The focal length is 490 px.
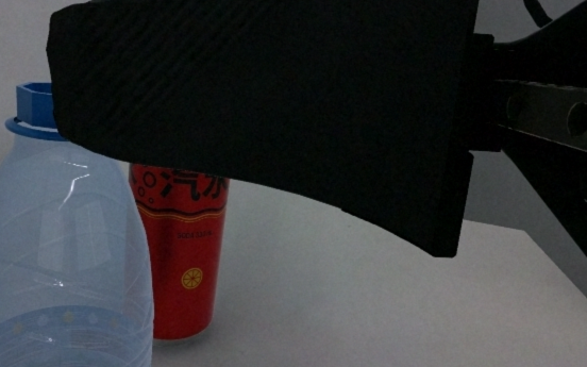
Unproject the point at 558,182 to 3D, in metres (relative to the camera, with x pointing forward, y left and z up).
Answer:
(0.083, -0.043, 0.000)

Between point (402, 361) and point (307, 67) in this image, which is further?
point (402, 361)

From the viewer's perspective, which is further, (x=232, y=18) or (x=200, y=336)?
(x=200, y=336)

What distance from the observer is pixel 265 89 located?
0.081m

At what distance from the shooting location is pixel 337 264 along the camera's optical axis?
431mm

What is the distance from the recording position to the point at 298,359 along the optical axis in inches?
11.60

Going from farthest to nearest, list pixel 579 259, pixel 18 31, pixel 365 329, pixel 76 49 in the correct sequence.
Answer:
pixel 579 259 → pixel 18 31 → pixel 365 329 → pixel 76 49

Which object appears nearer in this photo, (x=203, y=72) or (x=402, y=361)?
(x=203, y=72)

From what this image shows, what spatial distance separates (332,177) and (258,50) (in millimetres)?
24

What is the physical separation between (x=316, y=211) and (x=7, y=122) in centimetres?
43.0

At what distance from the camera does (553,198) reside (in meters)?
0.084

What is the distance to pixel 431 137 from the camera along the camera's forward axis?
85 mm

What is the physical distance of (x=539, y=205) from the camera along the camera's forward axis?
2.765ft

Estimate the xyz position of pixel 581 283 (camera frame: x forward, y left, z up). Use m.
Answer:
(0.873, -0.496, -0.174)

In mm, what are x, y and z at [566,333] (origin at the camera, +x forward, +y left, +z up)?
(382, -207, -114)

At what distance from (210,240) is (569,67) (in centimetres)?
21.5

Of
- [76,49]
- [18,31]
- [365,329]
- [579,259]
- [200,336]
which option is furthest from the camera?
[579,259]

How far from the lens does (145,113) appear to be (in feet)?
0.256

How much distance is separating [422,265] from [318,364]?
7.83 inches

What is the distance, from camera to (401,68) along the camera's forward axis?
82mm

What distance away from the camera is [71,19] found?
74 mm

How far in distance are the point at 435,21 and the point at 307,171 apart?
0.103 ft

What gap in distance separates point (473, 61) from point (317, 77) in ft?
0.084
